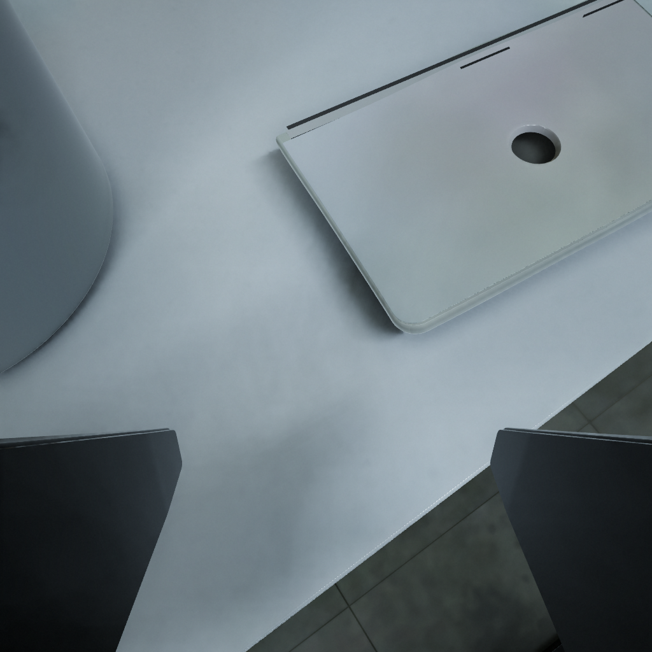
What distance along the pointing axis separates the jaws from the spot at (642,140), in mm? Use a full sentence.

Looking down the gripper's axis, the fingertips are behind the spot at (642,140) by 128 millimeters.

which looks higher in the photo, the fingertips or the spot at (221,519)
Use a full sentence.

In the photo, the fingertips appear higher than the spot at (221,519).

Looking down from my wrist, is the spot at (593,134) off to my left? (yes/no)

No.

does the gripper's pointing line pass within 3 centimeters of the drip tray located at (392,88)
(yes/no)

No.

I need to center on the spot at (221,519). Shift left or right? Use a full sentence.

With respect to the fingers, the spot at (221,519) is located on the left.

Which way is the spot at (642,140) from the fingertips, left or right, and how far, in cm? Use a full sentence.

Centering the tool tip on the spot at (642,140) calls for a sideways translation of 12.5 centimeters right.

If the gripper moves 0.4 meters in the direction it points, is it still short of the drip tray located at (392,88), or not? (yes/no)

No.

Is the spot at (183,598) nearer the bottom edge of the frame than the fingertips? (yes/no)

Yes.

